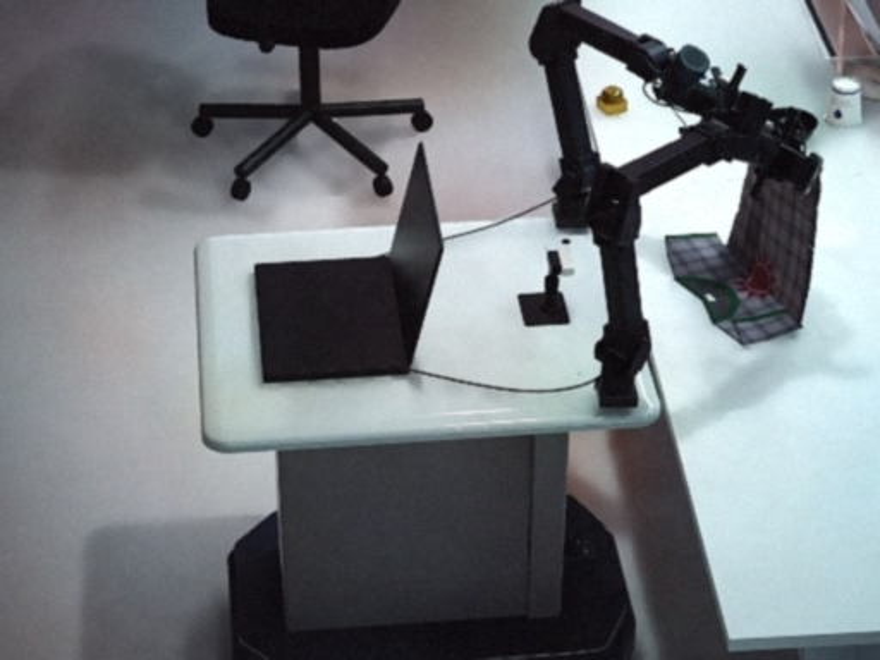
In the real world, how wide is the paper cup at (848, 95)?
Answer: 0.2 ft
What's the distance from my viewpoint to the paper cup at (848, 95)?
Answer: 17.0 ft
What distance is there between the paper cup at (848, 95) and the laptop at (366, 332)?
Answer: 4.2 ft
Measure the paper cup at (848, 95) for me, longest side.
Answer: 0.3 ft
